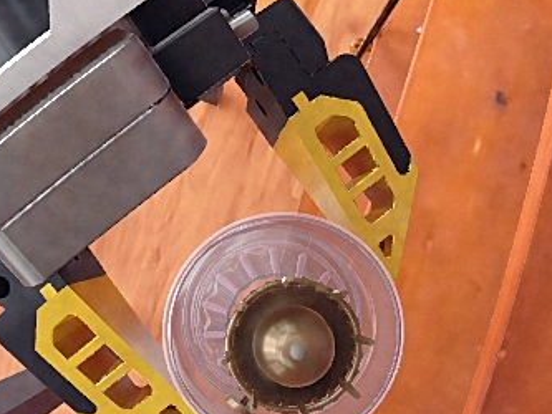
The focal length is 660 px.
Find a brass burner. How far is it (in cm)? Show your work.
Pixel: (302, 363)
Edge pixels: (225, 340), (361, 360)
Size in pixels = √((361 − 225)² + (360 − 340)²) = 137 px
Real size ≈ 3.1 cm
Distance = focal length × real size ÷ size in pixels = 660 × 3.1 ÷ 137 = 14.9 cm
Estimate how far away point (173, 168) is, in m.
0.10
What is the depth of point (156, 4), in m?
0.11
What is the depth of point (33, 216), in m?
0.10
